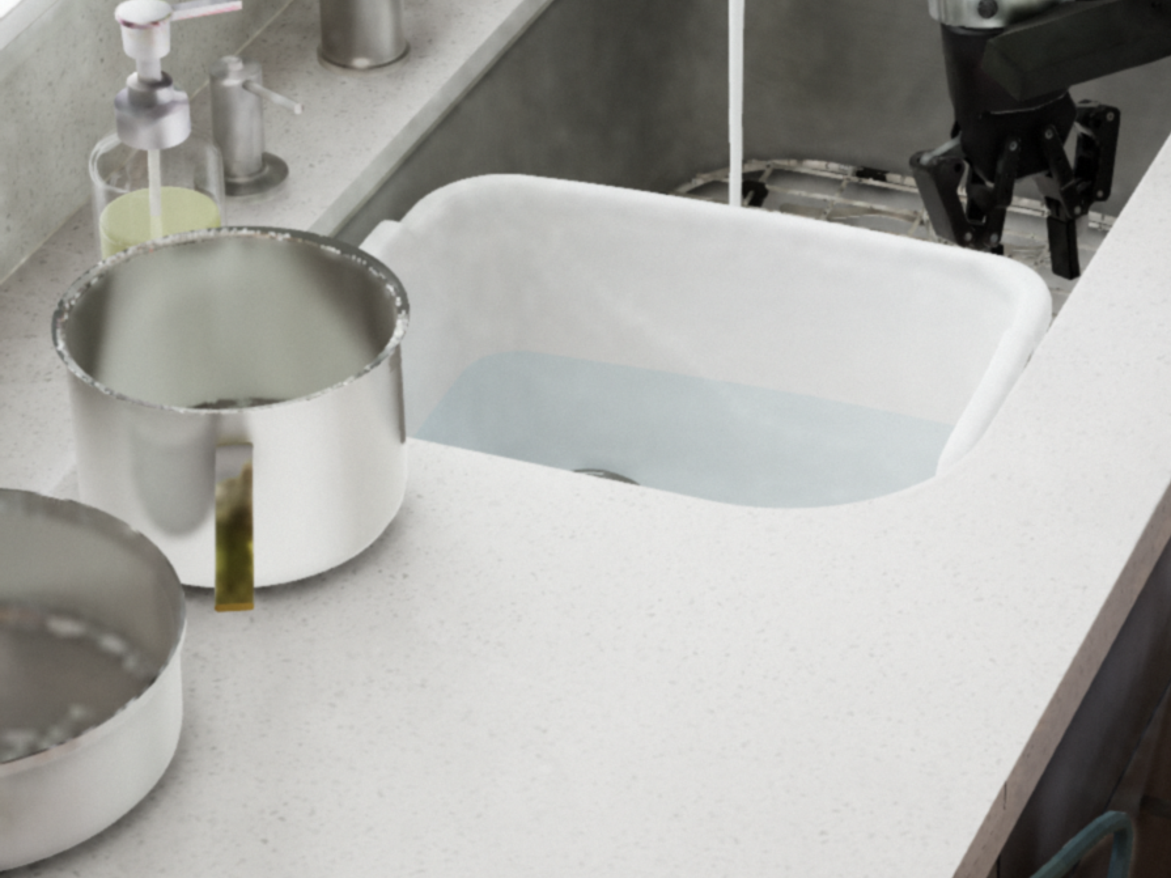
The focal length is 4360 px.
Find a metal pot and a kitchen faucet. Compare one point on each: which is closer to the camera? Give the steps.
Metal pot: pixel (253, 473), depth ~ 201.7 cm
Kitchen faucet: pixel (352, 42), depth ~ 248.5 cm
Depths: 201.7 < 248.5
Answer: metal pot
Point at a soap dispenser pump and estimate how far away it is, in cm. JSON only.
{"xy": [158, 114], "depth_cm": 215.7}
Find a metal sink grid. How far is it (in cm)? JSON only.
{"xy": [759, 190], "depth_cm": 280.7}
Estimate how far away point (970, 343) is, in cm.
240.3
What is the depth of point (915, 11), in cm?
277.6
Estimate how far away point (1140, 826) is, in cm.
233.3
